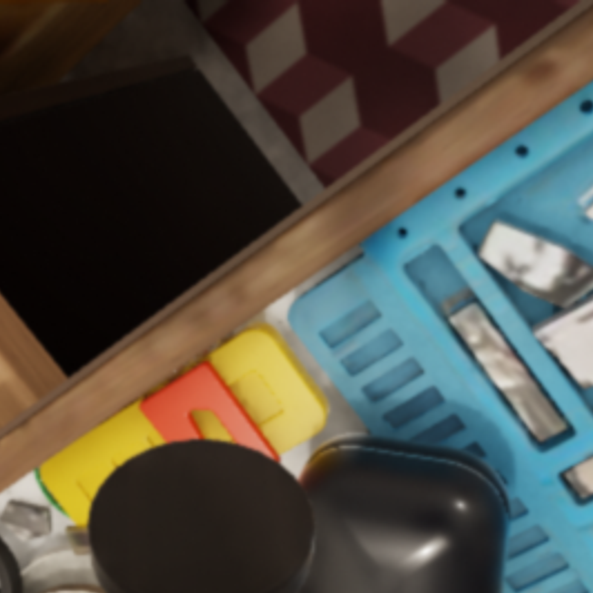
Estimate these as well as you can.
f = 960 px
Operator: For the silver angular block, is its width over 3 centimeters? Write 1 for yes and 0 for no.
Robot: 0
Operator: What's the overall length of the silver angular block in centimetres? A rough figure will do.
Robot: About 3 centimeters.
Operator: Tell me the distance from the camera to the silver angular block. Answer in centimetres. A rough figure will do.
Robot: About 22 centimeters.
